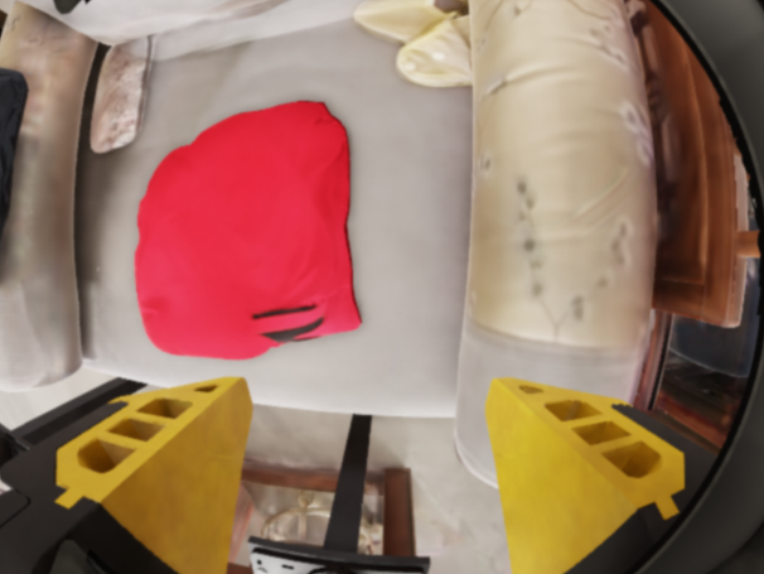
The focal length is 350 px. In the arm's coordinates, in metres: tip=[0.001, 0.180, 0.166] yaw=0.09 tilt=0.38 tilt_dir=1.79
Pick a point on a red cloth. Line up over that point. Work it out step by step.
Red cloth: pixel (259, 244)
Where the gripper would land: (381, 295)
Error right in the picture ≈ -0.109 m
Error up in the picture ≈ 0.048 m
Picture right, in the arm's axes = (cos(yaw), sin(yaw)) = (cos(0.09), sin(0.09)) = (0.996, 0.090)
Picture up, in the arm's axes = (-sin(yaw), cos(yaw)) = (-0.090, 0.996)
Move = error right · picture right + error up · picture up = -0.109 · (0.996, 0.090) + 0.048 · (-0.090, 0.996) = (-0.113, 0.038) m
Goal = tip + move = (0.001, 0.180) + (-0.113, 0.038) = (-0.112, 0.218) m
Length of the move = √((-0.113)² + 0.038²) = 0.119 m
Lined up already (within 0.02 m)? 0.119 ≥ 0.02, so no
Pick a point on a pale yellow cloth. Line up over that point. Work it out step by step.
Pale yellow cloth: pixel (431, 63)
Where the gripper would land: (381, 295)
Error right in the picture ≈ 0.048 m
Error up in the picture ≈ 0.230 m
Picture right, in the arm's axes = (cos(yaw), sin(yaw)) = (cos(0.09), sin(0.09)) = (0.996, 0.090)
Picture up, in the arm's axes = (-sin(yaw), cos(yaw)) = (-0.090, 0.996)
Move = error right · picture right + error up · picture up = 0.048 · (0.996, 0.090) + 0.230 · (-0.090, 0.996) = (0.027, 0.233) m
Goal = tip + move = (0.001, 0.180) + (0.027, 0.233) = (0.028, 0.413) m
Length of the move = √(0.027² + 0.233²) = 0.235 m
Lined up already (within 0.02 m)? 0.235 ≥ 0.02, so no
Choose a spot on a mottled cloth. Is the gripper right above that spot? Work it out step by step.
Mottled cloth: pixel (115, 126)
Where the gripper would land: (381, 295)
Error right in the picture ≈ -0.316 m
Error up in the picture ≈ 0.196 m
Picture right, in the arm's axes = (cos(yaw), sin(yaw)) = (cos(0.09), sin(0.09)) = (0.996, 0.090)
Picture up, in the arm's axes = (-sin(yaw), cos(yaw)) = (-0.090, 0.996)
Move = error right · picture right + error up · picture up = -0.316 · (0.996, 0.090) + 0.196 · (-0.090, 0.996) = (-0.332, 0.167) m
Goal = tip + move = (0.001, 0.180) + (-0.332, 0.167) = (-0.331, 0.347) m
Length of the move = √((-0.332)² + 0.167²) = 0.372 m
Lined up (within 0.02 m)? 0.372 ≥ 0.02, so no
